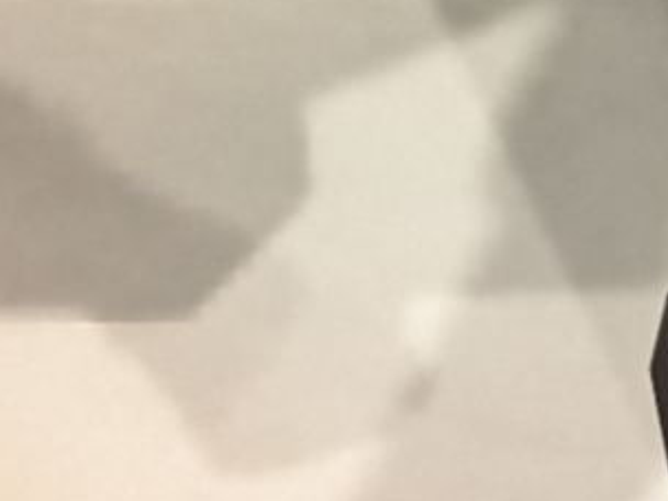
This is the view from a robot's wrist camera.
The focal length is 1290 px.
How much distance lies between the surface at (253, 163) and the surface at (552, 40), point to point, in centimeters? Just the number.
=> 6.9
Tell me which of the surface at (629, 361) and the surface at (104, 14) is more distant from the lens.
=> surface at (629, 361)
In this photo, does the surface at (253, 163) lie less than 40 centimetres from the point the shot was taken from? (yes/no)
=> yes
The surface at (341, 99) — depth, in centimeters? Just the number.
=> 27.5
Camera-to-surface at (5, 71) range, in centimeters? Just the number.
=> 26.8
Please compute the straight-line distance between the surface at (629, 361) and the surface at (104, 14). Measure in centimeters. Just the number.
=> 15.0
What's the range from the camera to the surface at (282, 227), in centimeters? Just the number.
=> 29.1
